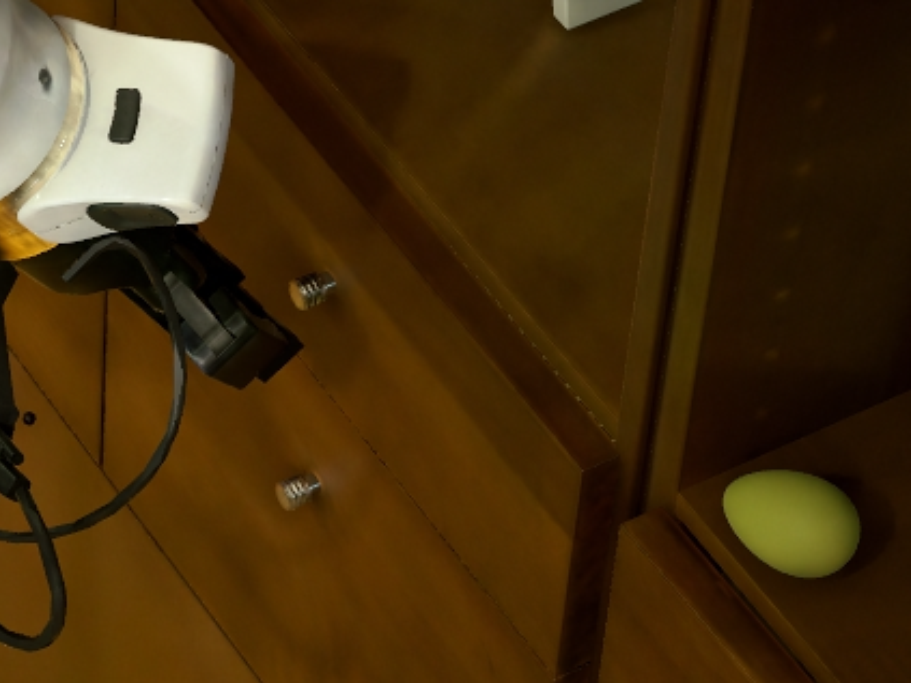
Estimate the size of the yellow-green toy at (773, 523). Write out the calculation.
True size: about 4.8 cm
Edge pixels: (728, 523), (858, 523)
Size in pixels = 858 - 728 = 130 px
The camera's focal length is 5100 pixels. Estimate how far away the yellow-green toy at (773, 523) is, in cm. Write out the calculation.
Depth = focal length * true size / size in pixels = 5100 * 4.8 / 130 = 188.3 cm
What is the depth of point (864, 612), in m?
1.84
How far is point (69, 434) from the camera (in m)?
2.38
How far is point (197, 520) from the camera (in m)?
2.27
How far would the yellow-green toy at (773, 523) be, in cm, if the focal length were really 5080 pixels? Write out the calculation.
Depth = focal length * true size / size in pixels = 5080 * 4.8 / 130 = 187.6 cm
